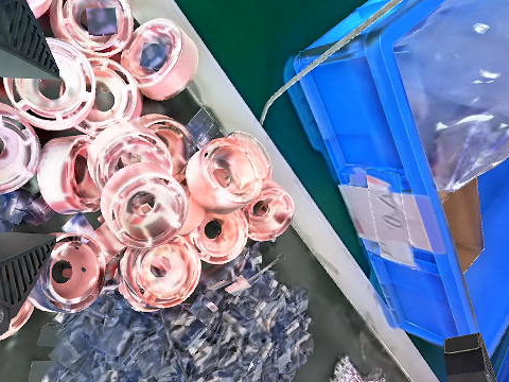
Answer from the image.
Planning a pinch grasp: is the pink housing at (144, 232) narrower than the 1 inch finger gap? Nope
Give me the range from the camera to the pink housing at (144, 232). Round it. Around 11 inches
